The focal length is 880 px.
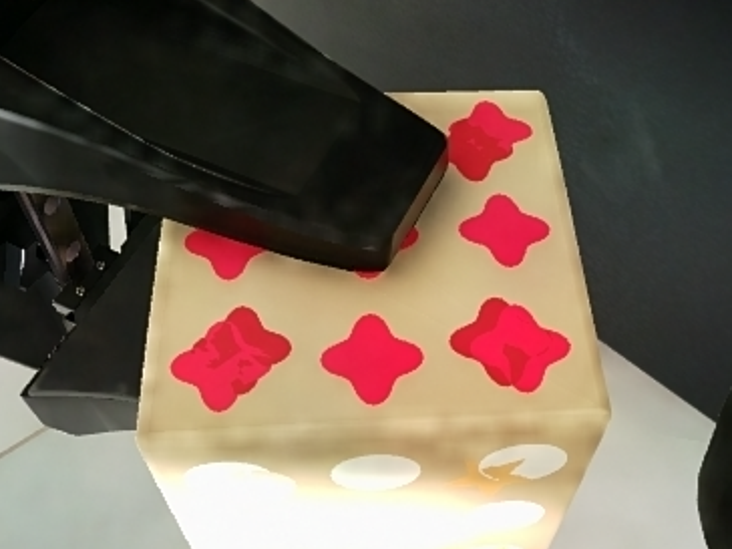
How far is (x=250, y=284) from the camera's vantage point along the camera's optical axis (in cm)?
11.2

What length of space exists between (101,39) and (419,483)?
3.04 inches

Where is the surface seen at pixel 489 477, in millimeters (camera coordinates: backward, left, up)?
(-112, -16, -26)

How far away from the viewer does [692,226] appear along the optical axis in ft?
1.064

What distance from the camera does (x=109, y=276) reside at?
0.606 ft

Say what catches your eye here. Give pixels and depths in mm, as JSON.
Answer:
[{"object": "puzzle cube", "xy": [348, 419], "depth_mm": 102}]

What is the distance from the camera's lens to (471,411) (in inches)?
4.03

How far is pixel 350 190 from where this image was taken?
0.112 meters

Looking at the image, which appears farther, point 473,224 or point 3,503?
point 3,503

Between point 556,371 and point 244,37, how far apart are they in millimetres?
63

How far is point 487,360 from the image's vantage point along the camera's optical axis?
0.346ft

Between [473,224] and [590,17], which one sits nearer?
[473,224]

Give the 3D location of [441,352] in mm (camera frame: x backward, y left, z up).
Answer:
(-107, -9, -9)

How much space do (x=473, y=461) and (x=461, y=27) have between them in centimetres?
29.9

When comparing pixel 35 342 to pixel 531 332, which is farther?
pixel 35 342

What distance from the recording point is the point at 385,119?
0.119 metres

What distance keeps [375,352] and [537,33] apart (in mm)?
264

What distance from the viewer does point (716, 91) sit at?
11.29 inches
